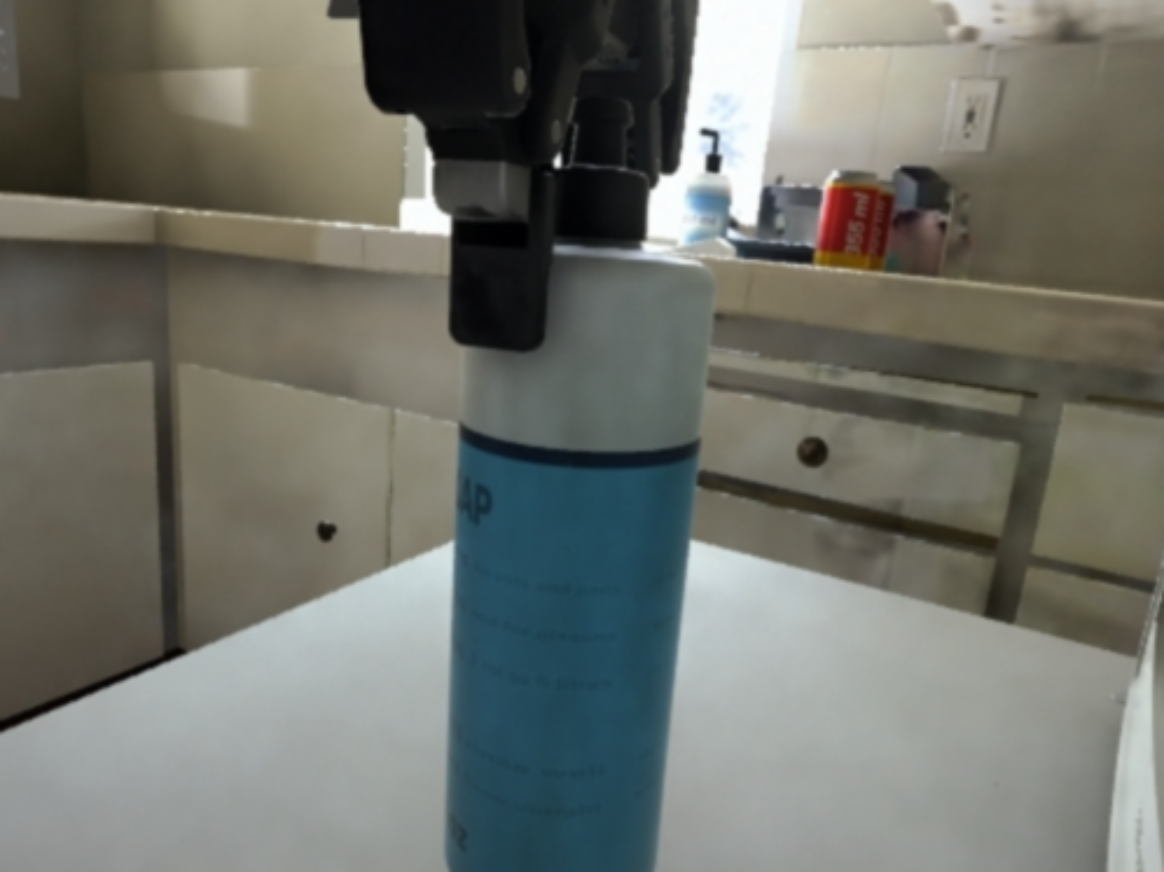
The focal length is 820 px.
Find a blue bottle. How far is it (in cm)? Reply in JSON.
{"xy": [608, 438], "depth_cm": 18.4}
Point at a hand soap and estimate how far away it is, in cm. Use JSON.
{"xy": [709, 206], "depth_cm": 118.0}
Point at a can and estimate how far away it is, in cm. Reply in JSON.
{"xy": [856, 223], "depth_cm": 98.3}
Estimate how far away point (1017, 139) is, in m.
1.265
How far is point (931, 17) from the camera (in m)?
1.305
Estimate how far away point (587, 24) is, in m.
0.163
